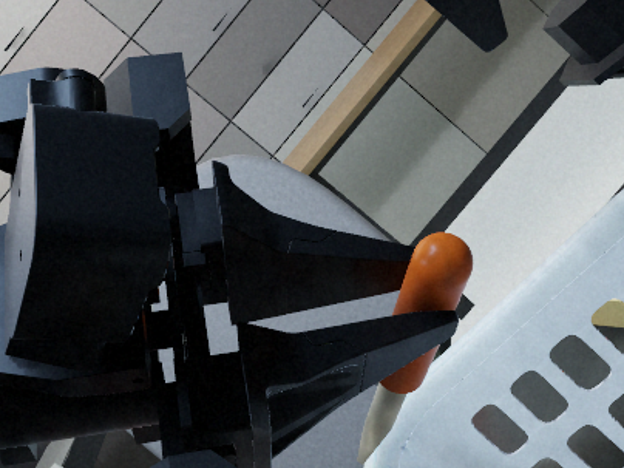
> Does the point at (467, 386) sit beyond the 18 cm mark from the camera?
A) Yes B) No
A
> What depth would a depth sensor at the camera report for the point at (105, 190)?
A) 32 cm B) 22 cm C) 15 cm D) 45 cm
B
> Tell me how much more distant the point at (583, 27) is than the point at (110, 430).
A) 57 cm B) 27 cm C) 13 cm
A
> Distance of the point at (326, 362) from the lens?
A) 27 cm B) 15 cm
A
